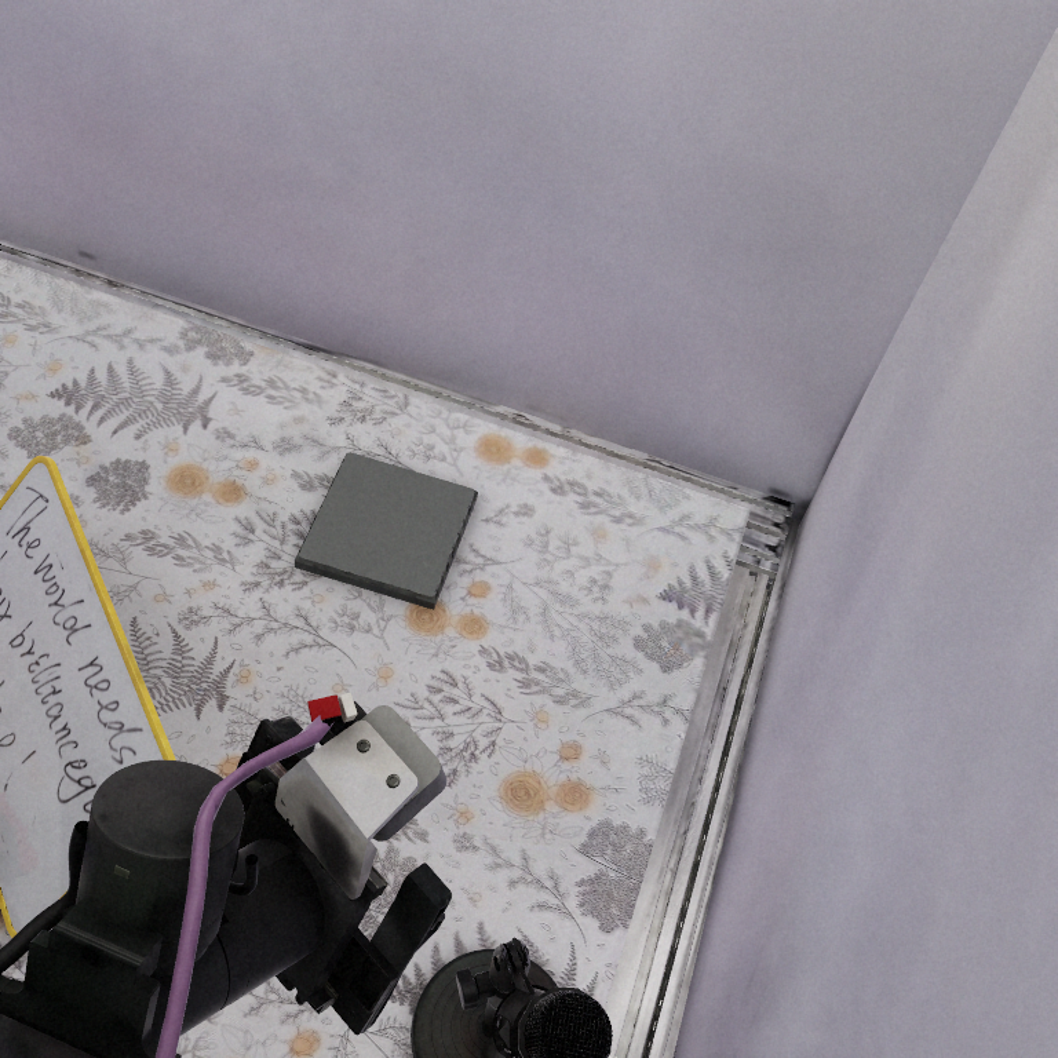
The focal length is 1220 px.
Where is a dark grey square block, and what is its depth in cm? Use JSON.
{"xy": [405, 559], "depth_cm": 109.2}
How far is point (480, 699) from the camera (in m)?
1.04
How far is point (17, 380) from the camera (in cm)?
117.7
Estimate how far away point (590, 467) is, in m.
1.20
